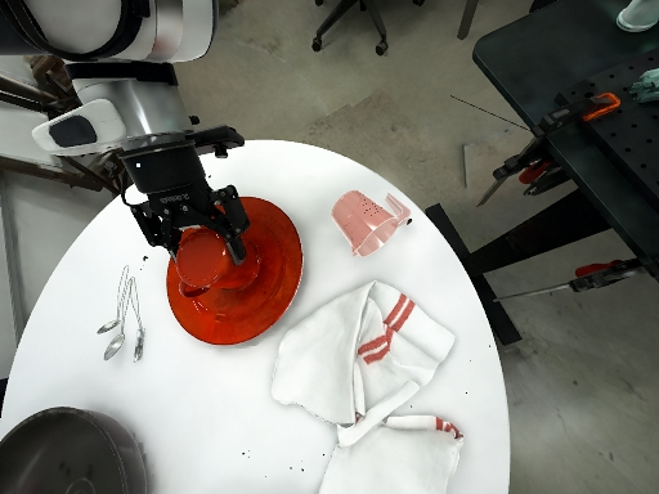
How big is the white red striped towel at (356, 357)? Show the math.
Physical size ~ 21.9 cm
Opposite edges: (312, 413), (406, 296)
Size in pixels = sqrt((406 - 312)**2 + (413 - 296)**2) = 150 px
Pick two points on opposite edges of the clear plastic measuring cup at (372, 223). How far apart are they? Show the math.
Physical size ~ 10.6 cm
Opposite edges: (345, 194), (388, 240)
Size in pixels = sqrt((388 - 345)**2 + (240 - 194)**2) = 63 px
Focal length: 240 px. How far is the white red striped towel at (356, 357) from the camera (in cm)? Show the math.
Distance from the camera = focal length * physical size / size in pixels = 240 * 21.9 / 150 = 35.0 cm
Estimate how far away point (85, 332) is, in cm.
47.8
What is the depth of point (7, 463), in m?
0.402
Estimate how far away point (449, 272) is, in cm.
37.1
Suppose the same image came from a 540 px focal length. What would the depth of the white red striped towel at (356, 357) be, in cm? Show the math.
Distance from the camera = focal length * physical size / size in pixels = 540 * 21.9 / 150 = 78.8 cm
